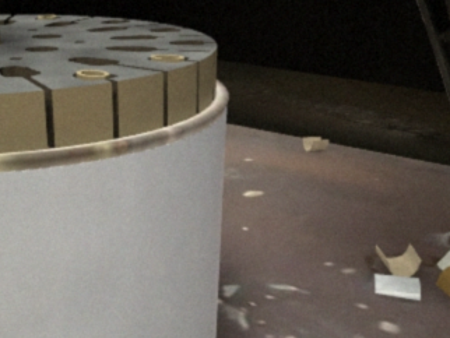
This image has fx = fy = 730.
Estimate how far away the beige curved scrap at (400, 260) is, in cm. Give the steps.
Real span ~ 1.5 cm
Opposite edges: (383, 262), (420, 258)
Span in the image = sqrt((420 - 383)**2 + (262 - 258)**2) = 37 px
Distance from the camera = focal length * real span / span in the image = 730 * 1.5 / 37 = 29.6 cm
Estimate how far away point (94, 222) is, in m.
0.144
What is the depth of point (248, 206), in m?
0.356
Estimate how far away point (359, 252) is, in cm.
30.7
